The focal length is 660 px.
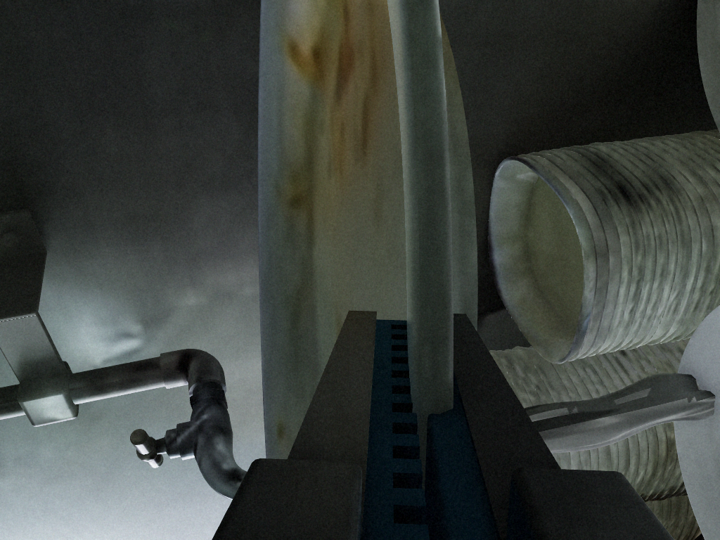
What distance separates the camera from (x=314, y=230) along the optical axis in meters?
0.251

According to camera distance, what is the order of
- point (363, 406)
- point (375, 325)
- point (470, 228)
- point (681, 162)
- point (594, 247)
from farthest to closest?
point (681, 162) > point (594, 247) > point (470, 228) > point (375, 325) > point (363, 406)

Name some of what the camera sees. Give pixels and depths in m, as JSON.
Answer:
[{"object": "metal tap handle", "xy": [146, 451], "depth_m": 0.401}]

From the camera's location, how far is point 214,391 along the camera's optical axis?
433 mm

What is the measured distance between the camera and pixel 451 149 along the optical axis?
0.104m

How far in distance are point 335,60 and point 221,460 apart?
27.3cm

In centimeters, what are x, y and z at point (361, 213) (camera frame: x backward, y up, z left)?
(-16.7, 1.4, 0.0)

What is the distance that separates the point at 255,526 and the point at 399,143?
109mm

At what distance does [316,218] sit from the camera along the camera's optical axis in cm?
24.8

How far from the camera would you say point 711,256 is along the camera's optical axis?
0.414m

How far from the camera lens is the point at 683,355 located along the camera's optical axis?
1.438ft

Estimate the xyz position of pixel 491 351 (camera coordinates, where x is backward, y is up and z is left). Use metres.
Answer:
(-0.568, -0.071, -0.113)

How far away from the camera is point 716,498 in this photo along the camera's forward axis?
44.2 centimetres

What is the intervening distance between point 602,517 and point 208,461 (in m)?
0.392

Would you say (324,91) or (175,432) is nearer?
(324,91)

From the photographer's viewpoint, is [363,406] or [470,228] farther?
[470,228]

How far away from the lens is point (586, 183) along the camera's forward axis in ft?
1.376

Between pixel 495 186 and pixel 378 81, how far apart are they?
37.2cm
